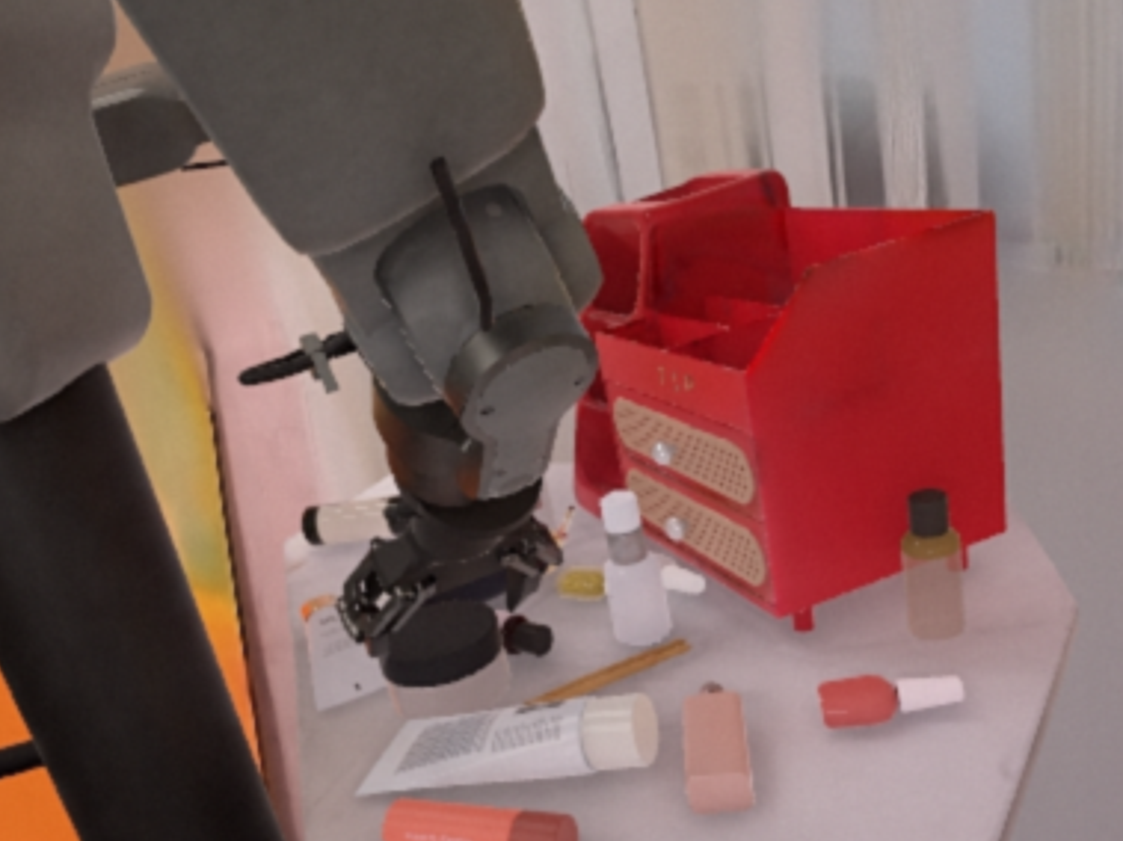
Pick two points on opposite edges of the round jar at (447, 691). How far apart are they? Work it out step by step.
True size ≈ 7.8 cm
Edges: (394, 705), (508, 676)
Size in pixels = √((508 − 394)² + (705 − 676)²) = 118 px
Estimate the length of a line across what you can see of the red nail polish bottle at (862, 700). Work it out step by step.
True size ≈ 4.0 cm
Edges: (820, 705), (897, 697)
Size in pixels = √((897 − 820)² + (705 − 697)²) = 77 px
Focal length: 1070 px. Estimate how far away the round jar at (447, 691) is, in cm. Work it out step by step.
Distance from the camera = focal length × true size ÷ size in pixels = 1070 × 7.8 ÷ 118 = 70.7 cm
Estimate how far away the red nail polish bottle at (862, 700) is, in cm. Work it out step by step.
Distance from the camera = focal length × true size ÷ size in pixels = 1070 × 4.0 ÷ 77 = 55.6 cm
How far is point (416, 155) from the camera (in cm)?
31.7
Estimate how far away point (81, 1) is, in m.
0.617
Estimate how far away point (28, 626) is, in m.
0.638
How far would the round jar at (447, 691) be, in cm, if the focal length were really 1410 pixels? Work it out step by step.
Distance from the camera = focal length × true size ÷ size in pixels = 1410 × 7.8 ÷ 118 = 93.2 cm
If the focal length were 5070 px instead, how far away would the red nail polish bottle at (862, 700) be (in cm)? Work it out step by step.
Distance from the camera = focal length × true size ÷ size in pixels = 5070 × 4.0 ÷ 77 = 263.4 cm
